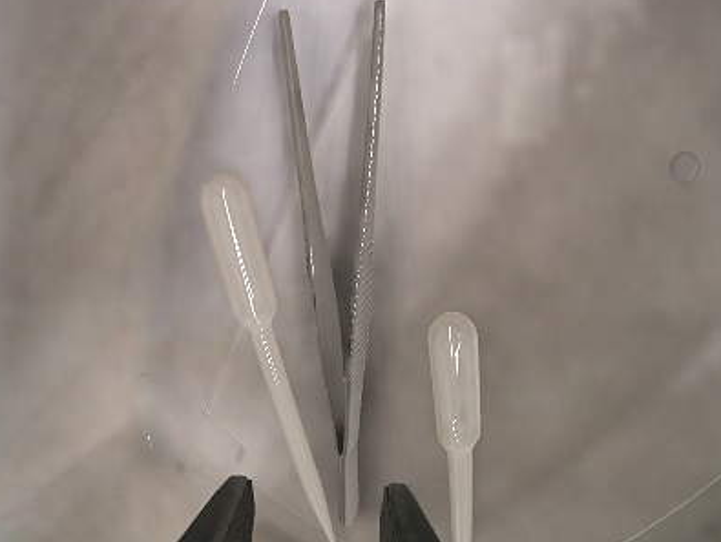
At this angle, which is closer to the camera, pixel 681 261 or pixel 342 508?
pixel 681 261

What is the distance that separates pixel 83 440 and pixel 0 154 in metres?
0.12

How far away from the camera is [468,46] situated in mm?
75

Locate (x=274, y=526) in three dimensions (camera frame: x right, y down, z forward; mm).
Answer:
(-34, 108, 172)

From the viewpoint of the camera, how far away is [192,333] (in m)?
0.14

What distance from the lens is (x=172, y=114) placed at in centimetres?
9.0

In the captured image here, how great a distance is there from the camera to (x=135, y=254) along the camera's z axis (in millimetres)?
110

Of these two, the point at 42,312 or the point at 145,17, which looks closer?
the point at 145,17

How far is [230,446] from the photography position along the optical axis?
6.20 inches

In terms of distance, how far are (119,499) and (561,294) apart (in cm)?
17.8

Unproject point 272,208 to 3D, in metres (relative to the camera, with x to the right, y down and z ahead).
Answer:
(-0.021, -0.015, 0.108)

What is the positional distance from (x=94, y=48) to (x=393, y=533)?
0.324 ft

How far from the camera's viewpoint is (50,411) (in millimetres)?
113

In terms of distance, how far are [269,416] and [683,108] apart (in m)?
0.13

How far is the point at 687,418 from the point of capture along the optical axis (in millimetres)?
87

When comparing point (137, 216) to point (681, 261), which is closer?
point (681, 261)

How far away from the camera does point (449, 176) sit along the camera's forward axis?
0.285ft
